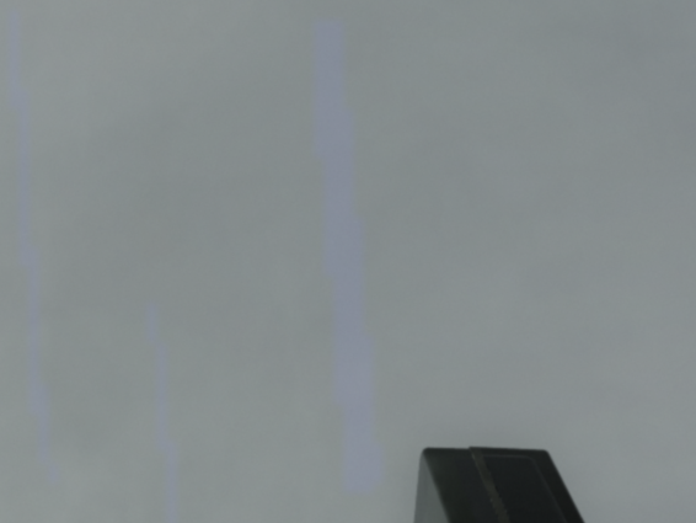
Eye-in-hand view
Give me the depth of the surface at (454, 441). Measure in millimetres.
Its depth is about 229 millimetres.
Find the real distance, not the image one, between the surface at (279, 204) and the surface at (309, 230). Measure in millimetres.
Somewhere around 6 millimetres.
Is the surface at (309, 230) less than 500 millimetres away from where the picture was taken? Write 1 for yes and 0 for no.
1
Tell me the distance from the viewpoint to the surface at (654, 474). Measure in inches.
Estimated at 9.1 inches.
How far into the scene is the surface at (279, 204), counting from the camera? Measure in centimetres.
Roughly 24.2 centimetres from the viewpoint.
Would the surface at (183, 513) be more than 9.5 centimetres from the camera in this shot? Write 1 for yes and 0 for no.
1
